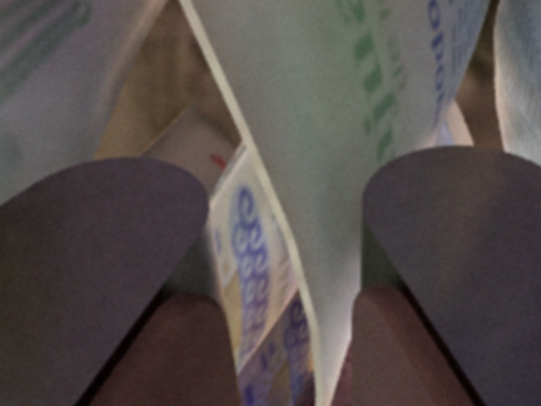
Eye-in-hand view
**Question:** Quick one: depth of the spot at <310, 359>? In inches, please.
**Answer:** 11.3 inches

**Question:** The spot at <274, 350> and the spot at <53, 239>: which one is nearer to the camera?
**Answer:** the spot at <53, 239>

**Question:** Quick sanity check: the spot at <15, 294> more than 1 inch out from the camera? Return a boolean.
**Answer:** true

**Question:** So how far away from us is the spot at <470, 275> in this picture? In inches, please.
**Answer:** 2.4 inches

